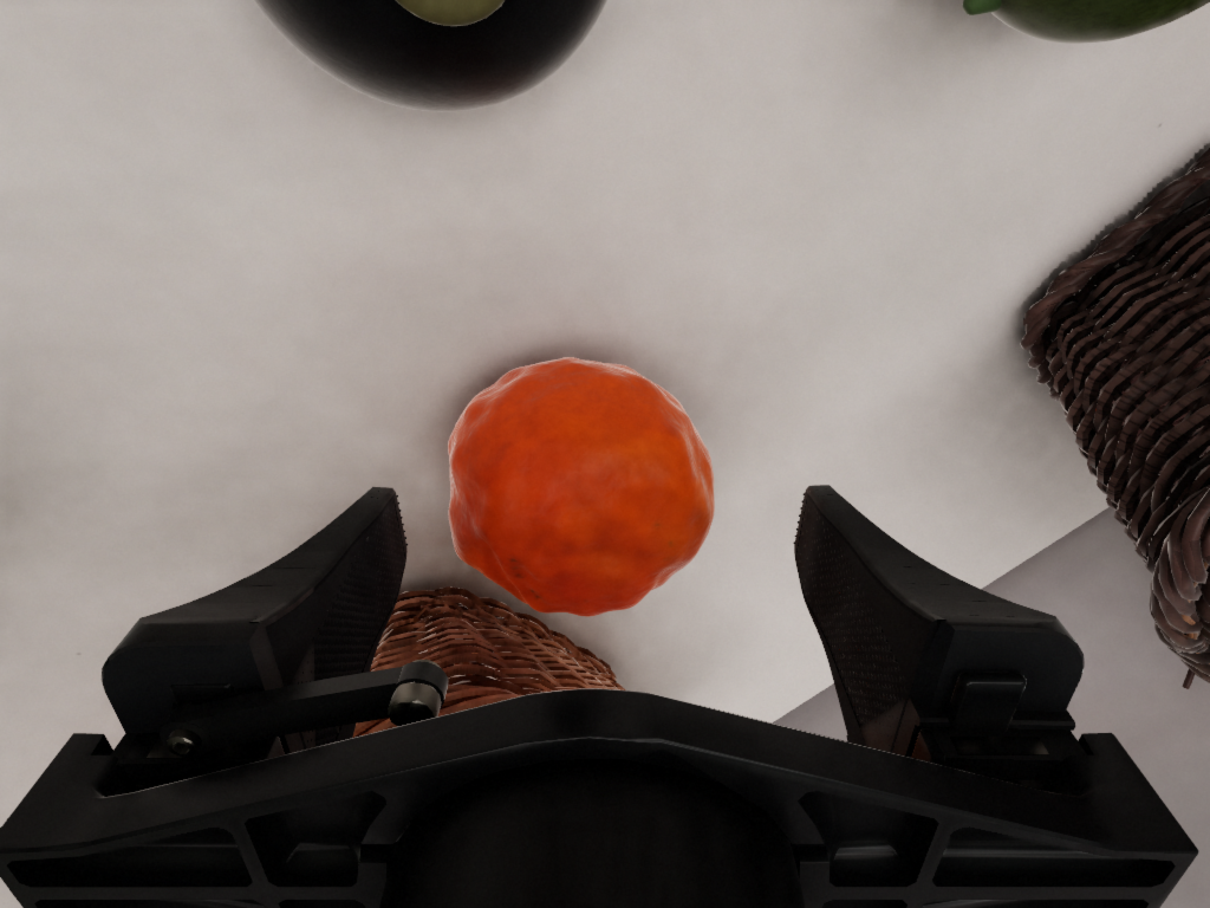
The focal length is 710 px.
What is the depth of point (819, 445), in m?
0.27
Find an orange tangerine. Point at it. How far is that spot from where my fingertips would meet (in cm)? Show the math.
Where the fingertips would meet: at (601, 522), depth: about 18.1 cm
Orange tangerine: at (616, 477), depth: about 16.8 cm
Ahead = object depth - fingertip depth = 16.8 - 18.1 = -1.3 cm
Right of the fingertips: about 0.4 cm
Down from the fingertips: about -1.2 cm
Distance = sqrt(ahead^2 + right^2 + down^2) = sqrt((-1.3)^2 + 0.4^2 + (-1.2)^2) = 1.8 cm
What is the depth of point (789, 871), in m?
0.09
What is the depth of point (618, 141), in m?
0.17
